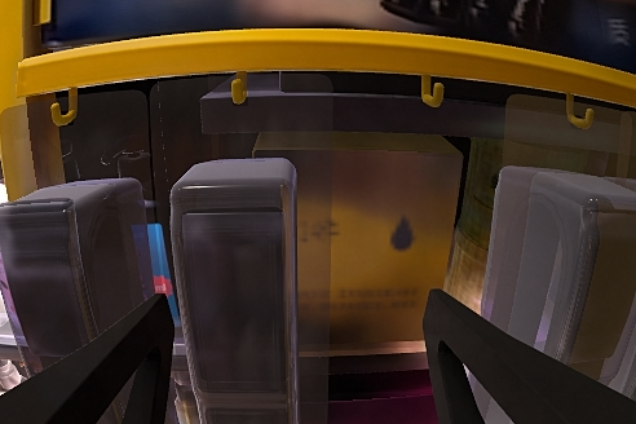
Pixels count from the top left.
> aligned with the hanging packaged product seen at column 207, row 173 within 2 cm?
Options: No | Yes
No
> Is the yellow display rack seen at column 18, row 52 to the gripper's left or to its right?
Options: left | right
left
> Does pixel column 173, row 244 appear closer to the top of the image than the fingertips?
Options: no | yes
yes
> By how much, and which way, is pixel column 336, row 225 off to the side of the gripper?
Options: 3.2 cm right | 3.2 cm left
3.2 cm right
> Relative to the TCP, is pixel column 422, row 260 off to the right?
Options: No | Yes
Yes
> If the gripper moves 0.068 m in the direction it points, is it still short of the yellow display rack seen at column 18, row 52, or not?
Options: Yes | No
Yes
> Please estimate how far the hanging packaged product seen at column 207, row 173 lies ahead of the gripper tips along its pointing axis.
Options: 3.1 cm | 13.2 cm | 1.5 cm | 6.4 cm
6.4 cm
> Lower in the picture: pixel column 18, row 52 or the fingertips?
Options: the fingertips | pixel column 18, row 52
the fingertips
